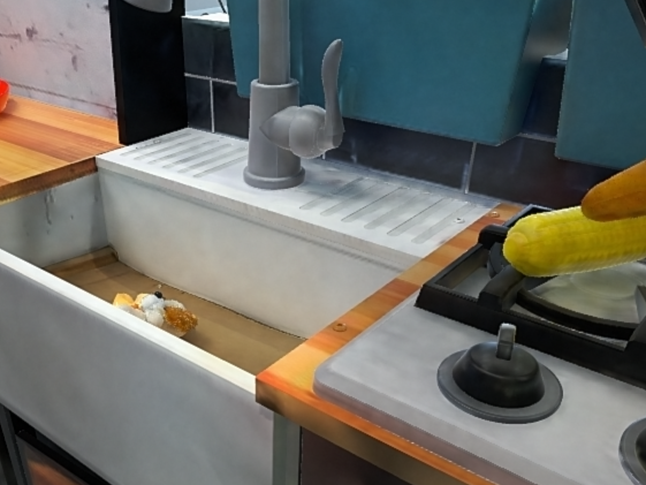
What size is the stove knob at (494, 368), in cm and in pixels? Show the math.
Physical size ≈ 3.2 cm
Endpoints: (477, 344), (523, 407)
Size in the image = √((523 - 477)² + (407 - 344)²) = 78 px
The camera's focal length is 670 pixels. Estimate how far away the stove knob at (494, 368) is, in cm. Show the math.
Depth = focal length · physical size / size in the image = 670 · 3.2 / 78 = 27.5 cm
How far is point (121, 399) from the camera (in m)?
0.415
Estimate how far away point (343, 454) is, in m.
0.319
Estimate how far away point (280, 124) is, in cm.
48.3
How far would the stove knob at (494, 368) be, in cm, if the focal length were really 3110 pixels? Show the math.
Depth = focal length · physical size / size in the image = 3110 · 3.2 / 78 = 127.6 cm
